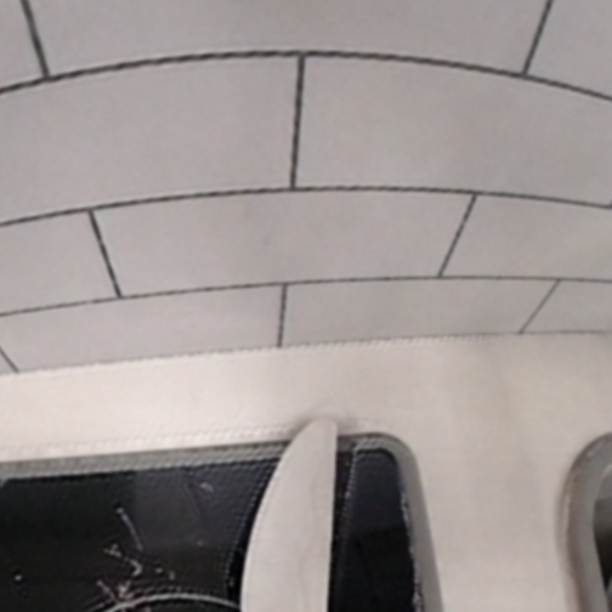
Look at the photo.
- Please determine how far apart the point at (x=601, y=71) and the knife at (x=287, y=520) are.
1: 0.267 m
2: 0.147 m
- 2
- quick check: the knife at (x=287, y=520) or the point at (x=6, y=395) closer to cam?
1: the knife at (x=287, y=520)
2: the point at (x=6, y=395)
- 1
- I'm trying to tell which is farther from the camera, the point at (x=385, y=131) or the point at (x=511, y=428).
1: the point at (x=511, y=428)
2: the point at (x=385, y=131)
- 1
- Which one is farther, camera-wise: the point at (x=601, y=71) or the point at (x=576, y=402)?
1: the point at (x=576, y=402)
2: the point at (x=601, y=71)
- 1
- Which one's further back, the point at (x=224, y=361) or the point at (x=401, y=499)?
1: the point at (x=401, y=499)
2: the point at (x=224, y=361)
- 2
- dist the point at (x=6, y=395) to the point at (x=224, y=361)?
1: 0.166 m
2: 0.082 m
- 2
